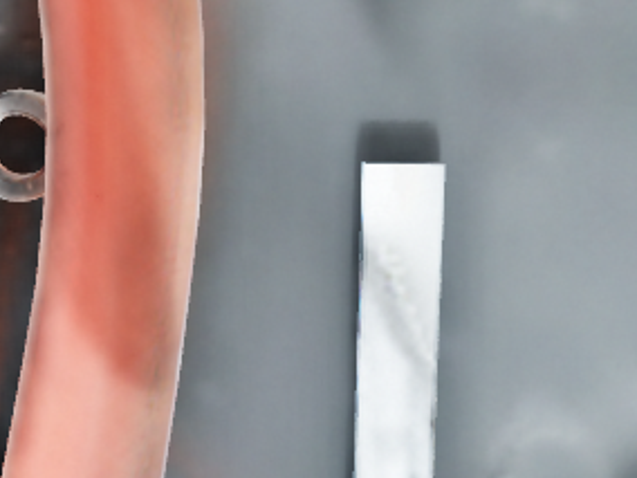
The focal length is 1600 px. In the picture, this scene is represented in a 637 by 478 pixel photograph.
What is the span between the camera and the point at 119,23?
0.143 metres

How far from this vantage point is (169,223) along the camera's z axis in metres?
0.149

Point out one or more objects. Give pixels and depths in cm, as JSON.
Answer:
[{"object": "small ring spanner", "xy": [386, 317], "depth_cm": 17.9}]

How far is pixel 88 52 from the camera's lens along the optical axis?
144mm

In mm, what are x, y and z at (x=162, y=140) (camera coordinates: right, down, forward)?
(-14, -9, 146)

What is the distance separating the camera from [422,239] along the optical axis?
17.8 cm

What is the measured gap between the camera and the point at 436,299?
7.06 inches

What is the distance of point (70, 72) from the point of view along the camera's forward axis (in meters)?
0.145

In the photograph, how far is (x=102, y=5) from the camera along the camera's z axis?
143 millimetres

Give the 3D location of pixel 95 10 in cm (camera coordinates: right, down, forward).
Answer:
(-2.0, -2.0, 14.3)

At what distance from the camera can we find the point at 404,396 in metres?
0.181

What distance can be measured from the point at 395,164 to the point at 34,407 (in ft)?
0.164
